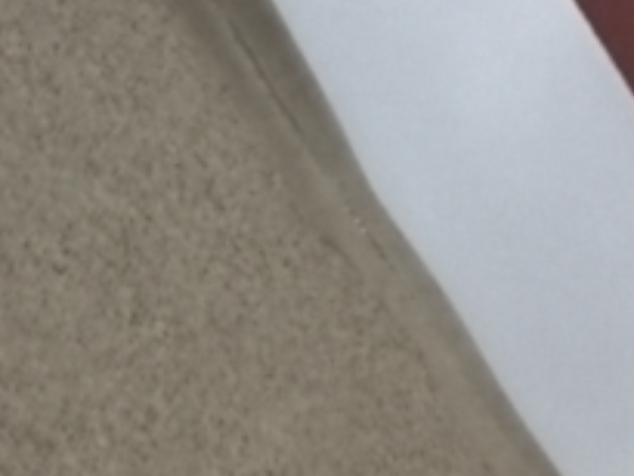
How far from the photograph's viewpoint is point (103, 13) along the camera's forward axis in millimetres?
474

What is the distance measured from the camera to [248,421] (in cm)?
46.1

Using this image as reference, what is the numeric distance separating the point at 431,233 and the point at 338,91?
5.2cm

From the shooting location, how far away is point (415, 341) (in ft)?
1.775

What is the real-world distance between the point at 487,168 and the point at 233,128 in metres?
0.144

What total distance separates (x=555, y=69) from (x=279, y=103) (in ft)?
0.596

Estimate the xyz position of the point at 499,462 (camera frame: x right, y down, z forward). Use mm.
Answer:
(51, 62, 570)

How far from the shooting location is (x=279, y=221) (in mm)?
510

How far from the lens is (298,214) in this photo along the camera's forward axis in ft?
1.710

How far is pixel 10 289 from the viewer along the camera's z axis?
0.409 metres

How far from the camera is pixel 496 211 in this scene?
628 mm

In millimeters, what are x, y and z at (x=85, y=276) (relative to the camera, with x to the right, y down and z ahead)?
(-49, 8, 429)

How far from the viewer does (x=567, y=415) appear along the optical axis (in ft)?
2.061

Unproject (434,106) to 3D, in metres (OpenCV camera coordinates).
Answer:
(0.036, -0.040, 0.615)

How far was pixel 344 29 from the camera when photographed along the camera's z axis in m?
0.584

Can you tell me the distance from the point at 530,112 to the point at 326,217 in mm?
159
